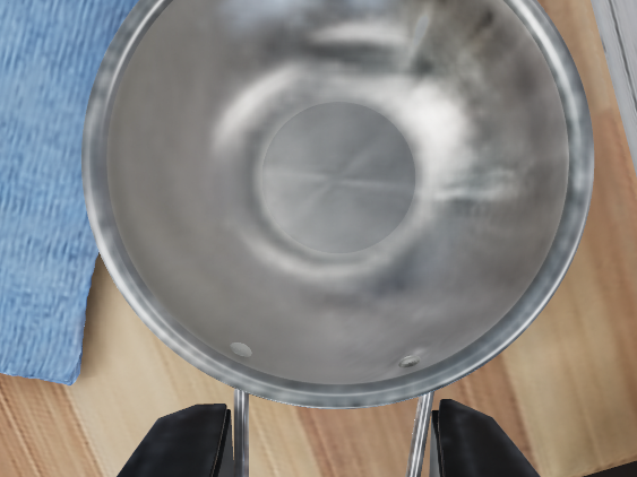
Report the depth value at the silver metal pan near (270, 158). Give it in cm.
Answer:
18.2
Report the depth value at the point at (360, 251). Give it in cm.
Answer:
17.9
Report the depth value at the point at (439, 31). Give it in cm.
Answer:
17.2
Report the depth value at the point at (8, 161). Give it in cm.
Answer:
20.4
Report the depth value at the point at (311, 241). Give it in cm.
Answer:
18.0
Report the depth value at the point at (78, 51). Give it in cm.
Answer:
19.8
